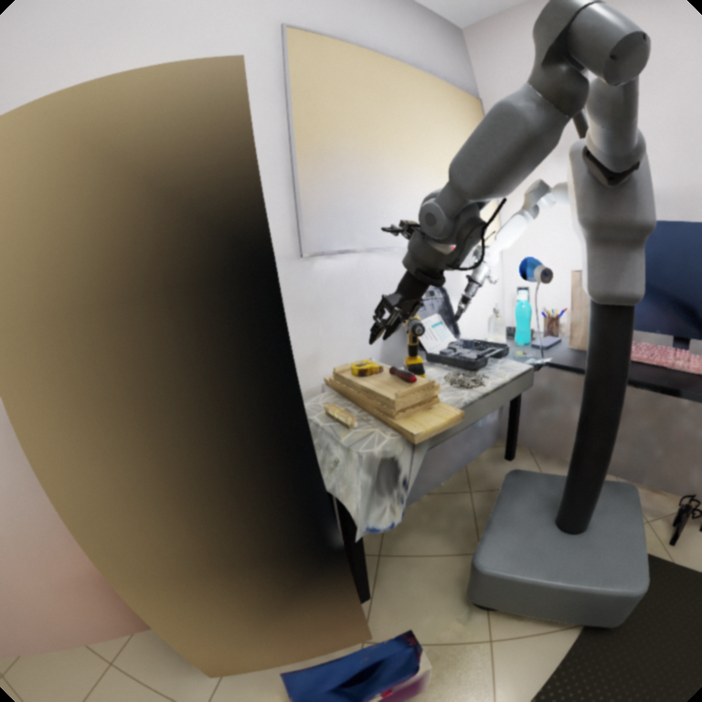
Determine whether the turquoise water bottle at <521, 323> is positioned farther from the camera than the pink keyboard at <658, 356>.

Yes

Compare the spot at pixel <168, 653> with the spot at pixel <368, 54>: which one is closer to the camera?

The spot at pixel <168, 653>

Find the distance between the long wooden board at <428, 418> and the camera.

70.8 cm

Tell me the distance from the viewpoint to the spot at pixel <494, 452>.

177.9 cm

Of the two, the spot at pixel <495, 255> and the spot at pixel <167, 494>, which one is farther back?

The spot at pixel <495, 255>

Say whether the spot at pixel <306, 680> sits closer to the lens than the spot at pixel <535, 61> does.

No

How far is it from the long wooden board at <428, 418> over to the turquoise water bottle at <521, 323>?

77.4 cm

